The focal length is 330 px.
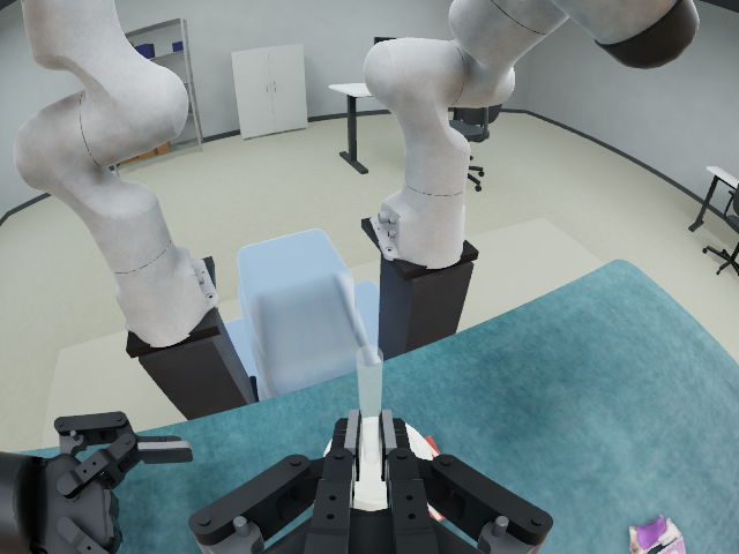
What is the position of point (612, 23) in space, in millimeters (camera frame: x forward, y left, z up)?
(137, -170, 178)

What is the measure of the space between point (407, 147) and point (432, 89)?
0.119 meters

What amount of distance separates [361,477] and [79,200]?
16.70 inches

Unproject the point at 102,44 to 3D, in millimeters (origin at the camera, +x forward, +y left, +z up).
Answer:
(201, 278, 242)

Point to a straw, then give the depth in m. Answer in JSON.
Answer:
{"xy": [373, 377], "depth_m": 0.133}

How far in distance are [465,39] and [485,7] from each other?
56 mm

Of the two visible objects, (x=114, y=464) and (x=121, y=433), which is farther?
(x=121, y=433)

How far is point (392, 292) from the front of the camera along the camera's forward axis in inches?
27.78

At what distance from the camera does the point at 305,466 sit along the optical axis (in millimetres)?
119

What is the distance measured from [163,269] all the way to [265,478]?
1.311ft

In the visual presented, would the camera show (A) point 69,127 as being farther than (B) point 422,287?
No

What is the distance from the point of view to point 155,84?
0.271m

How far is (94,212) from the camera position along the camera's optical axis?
0.302m

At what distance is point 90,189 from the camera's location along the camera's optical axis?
29.1 cm

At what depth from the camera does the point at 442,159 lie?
47.9cm

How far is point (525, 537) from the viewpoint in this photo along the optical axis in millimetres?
79

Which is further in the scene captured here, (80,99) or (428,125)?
(428,125)

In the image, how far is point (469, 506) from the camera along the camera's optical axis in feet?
0.333

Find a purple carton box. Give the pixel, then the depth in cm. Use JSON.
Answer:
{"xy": [635, 536], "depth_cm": 21.9}
